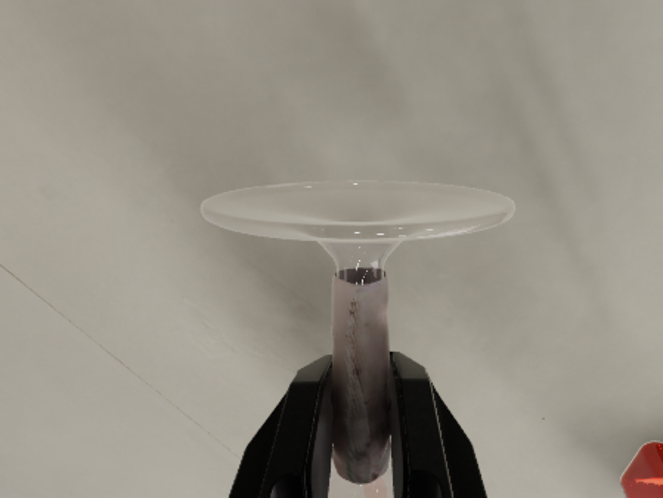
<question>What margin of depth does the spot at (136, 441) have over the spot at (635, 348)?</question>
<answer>134 millimeters</answer>
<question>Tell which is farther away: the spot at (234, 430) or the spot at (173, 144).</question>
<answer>the spot at (234, 430)</answer>
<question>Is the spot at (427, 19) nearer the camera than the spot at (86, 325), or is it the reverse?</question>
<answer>the spot at (427, 19)</answer>
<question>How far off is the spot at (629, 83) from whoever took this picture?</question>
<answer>121 millimeters</answer>
